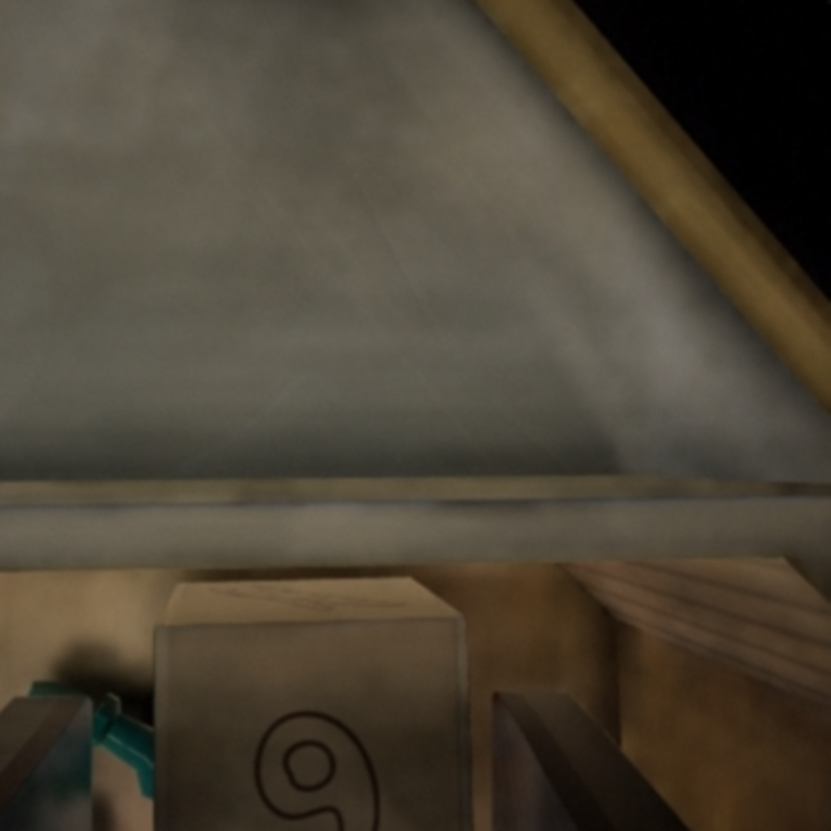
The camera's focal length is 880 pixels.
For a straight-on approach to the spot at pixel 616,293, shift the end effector 44 millimeters right and 54 millimeters up.
